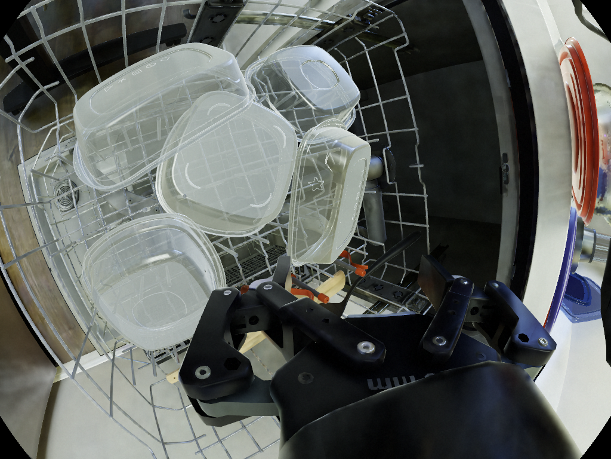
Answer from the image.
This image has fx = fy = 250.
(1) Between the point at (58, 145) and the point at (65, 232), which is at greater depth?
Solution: the point at (65, 232)
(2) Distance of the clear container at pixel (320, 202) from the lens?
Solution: 11.5 inches
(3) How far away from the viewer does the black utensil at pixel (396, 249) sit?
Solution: 17.1 inches
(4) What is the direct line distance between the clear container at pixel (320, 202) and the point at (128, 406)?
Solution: 27.0 inches
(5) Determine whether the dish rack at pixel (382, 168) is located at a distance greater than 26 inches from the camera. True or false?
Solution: false
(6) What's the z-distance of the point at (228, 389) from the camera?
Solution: 2.4 inches
